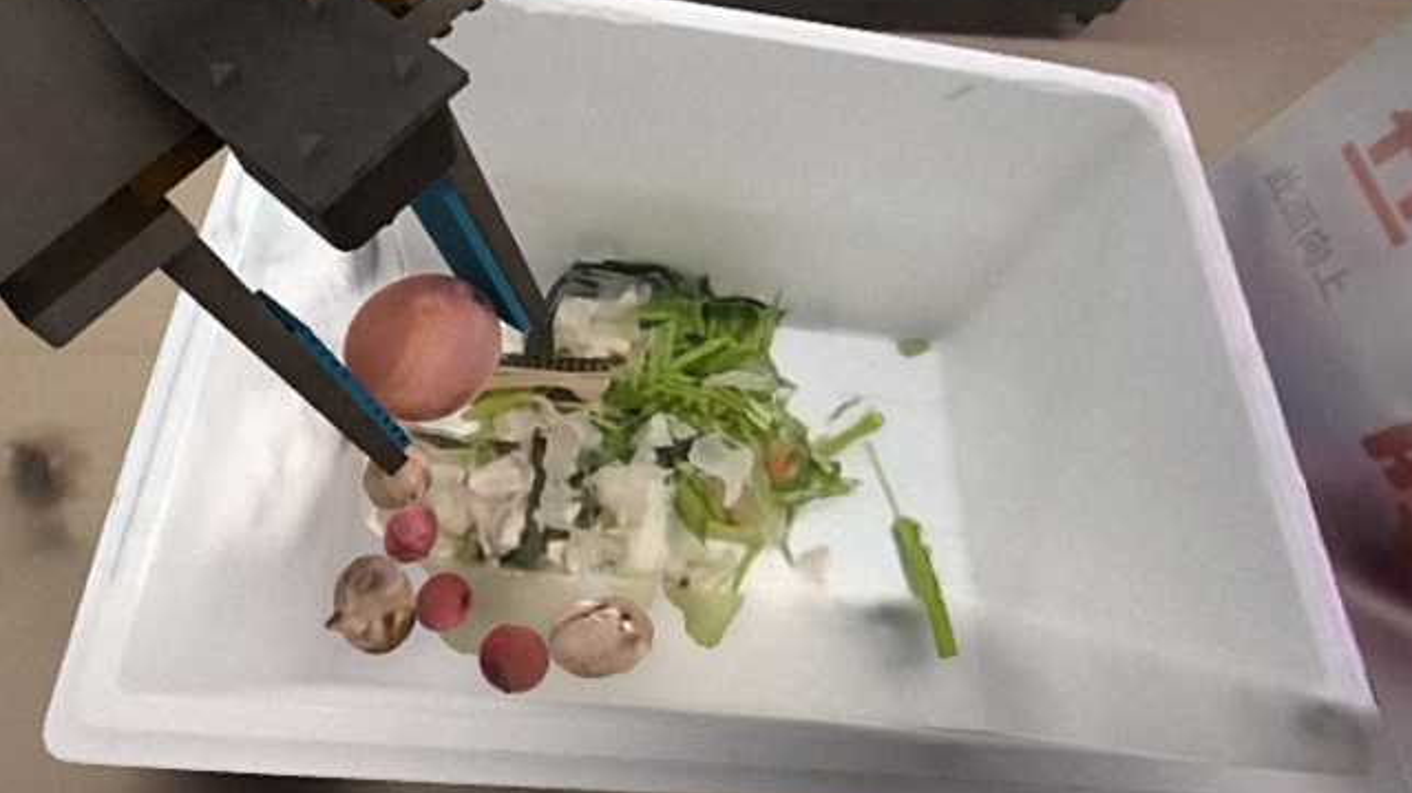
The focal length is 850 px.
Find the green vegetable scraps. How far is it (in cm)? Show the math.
Pixel: (721, 383)
Edges: (680, 426), (685, 303)
Span in pixels = sqrt((685 - 680)^2 + (426 - 303)^2) = 123 px
Actual span ≈ 10.7 cm
Distance from the camera = focal length * actual span / span in pixels = 850 * 10.7 / 123 = 73.9 cm
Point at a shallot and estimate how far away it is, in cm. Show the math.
Pixel: (427, 316)
Edges: (374, 293), (477, 396)
Span in pixels = sqrt((477 - 374)^2 + (396 - 293)^2) = 146 px
Actual span ≈ 3.3 cm
Distance from the camera = focal length * actual span / span in pixels = 850 * 3.3 / 146 = 19.2 cm
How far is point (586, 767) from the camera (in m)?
0.351
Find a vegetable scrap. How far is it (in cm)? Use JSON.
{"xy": [641, 526], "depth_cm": 65.7}
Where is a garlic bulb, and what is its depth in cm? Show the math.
Pixel: (593, 626)
Edges: (550, 637), (654, 637)
Span in pixels = 654 - 550 = 104 px
Actual span ≈ 7.5 cm
Distance from the camera = focal length * actual span / span in pixels = 850 * 7.5 / 104 = 61.3 cm
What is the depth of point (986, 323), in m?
0.729
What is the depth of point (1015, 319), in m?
0.692
